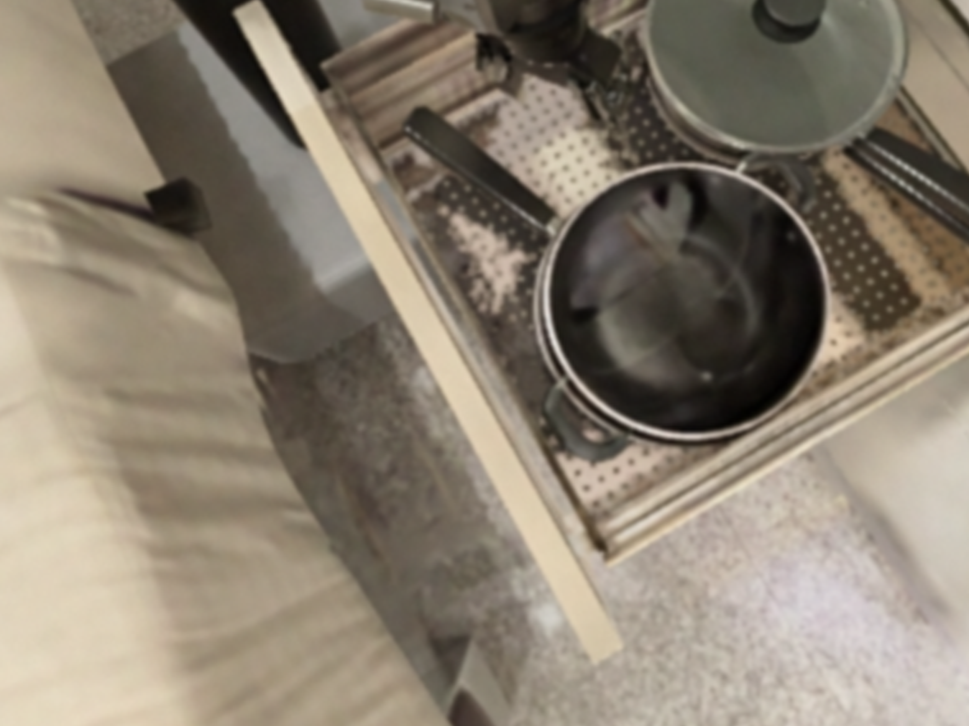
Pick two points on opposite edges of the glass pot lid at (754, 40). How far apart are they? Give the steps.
True span: about 22.0 cm
Opposite edges: (644, 40), (906, 40)
Span in pixels = 906 - 644 = 262 px
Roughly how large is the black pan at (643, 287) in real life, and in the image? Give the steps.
True span: about 22.6 cm
Opposite edges: (547, 324), (828, 288)
Span in pixels = sqrt((828 - 547)^2 + (324 - 288)^2) = 283 px
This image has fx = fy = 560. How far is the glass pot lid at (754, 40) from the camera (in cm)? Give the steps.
Distance = focal length * true span / span in pixels = 560 * 22.0 / 262 = 47.0 cm
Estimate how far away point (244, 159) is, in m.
0.78
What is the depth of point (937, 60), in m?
0.48
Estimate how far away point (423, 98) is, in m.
0.49
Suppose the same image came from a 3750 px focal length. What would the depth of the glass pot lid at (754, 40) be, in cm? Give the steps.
Distance = focal length * true span / span in pixels = 3750 * 22.0 / 262 = 314.9 cm
